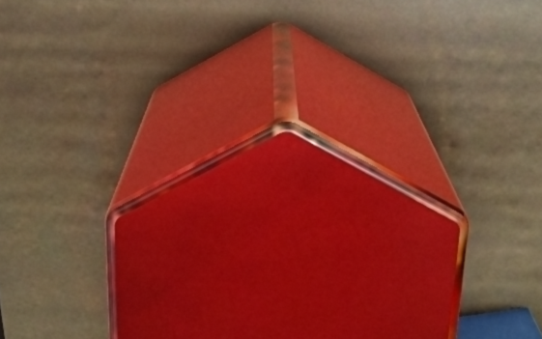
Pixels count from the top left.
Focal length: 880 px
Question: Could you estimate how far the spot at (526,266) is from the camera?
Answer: 5.3 inches.

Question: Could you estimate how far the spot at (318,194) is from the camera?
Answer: 3.4 inches.

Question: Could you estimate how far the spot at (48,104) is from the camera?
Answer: 4.9 inches.

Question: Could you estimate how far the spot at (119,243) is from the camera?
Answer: 3.4 inches.

